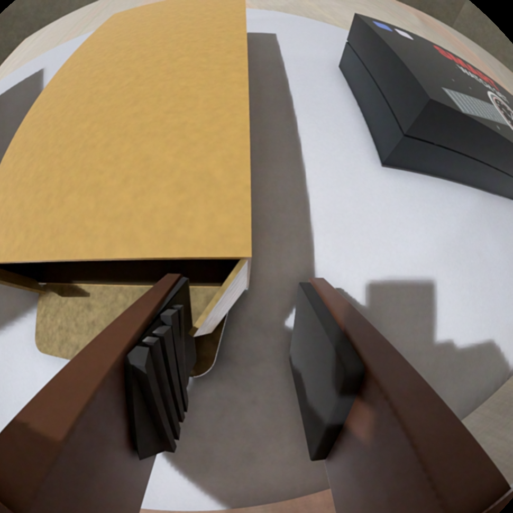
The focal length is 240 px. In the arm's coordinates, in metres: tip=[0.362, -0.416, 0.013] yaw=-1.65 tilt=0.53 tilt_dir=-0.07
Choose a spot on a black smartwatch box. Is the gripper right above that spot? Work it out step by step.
Black smartwatch box: at (436, 108)
Going straight down, the gripper lands at: (244, 322)
Gap right in the picture ~ 0.069 m
Gap up in the picture ~ 0.073 m
Picture right, in the arm's axes = (cos(yaw), sin(yaw)) = (cos(-1.65), sin(-1.65)) = (-0.079, -0.997)
Picture up, in the arm's axes = (-sin(yaw), cos(yaw)) = (0.997, -0.079)
Move = gap right * picture right + gap up * picture up = 0.069 * (-0.079, -0.997) + 0.073 * (0.997, -0.079) = (0.067, -0.075) m
Target = tip + move = (0.362, -0.416) + (0.067, -0.075) = (0.429, -0.491) m
Length of the move = sqrt(0.067**2 + (-0.075)**2) = 0.101 m
Lined up (within 0.02 m)? 0.101 >= 0.02, so no
